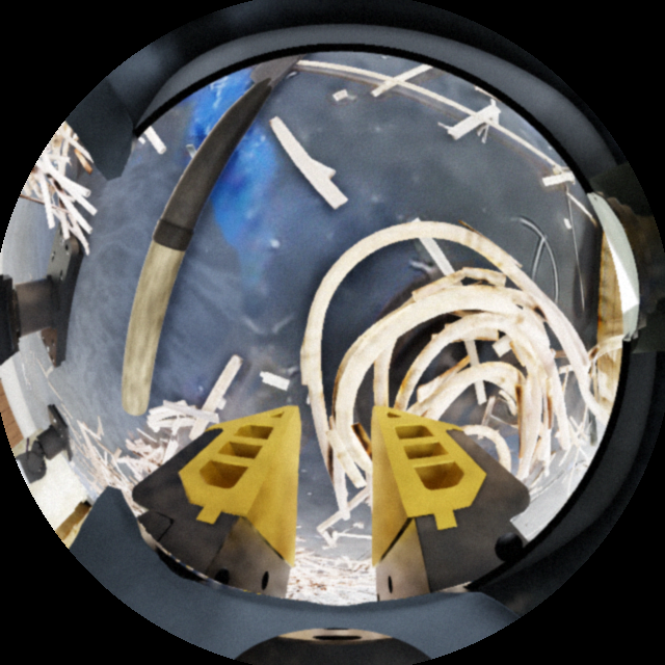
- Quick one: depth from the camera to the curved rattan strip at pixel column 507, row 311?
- 3.4 inches.
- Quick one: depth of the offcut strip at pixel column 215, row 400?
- 6.2 inches.
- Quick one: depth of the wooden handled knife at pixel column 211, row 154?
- 3.9 inches.
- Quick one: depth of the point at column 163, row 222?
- 4.2 inches.
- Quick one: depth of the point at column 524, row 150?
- 3.9 inches.
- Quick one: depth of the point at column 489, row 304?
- 3.4 inches.
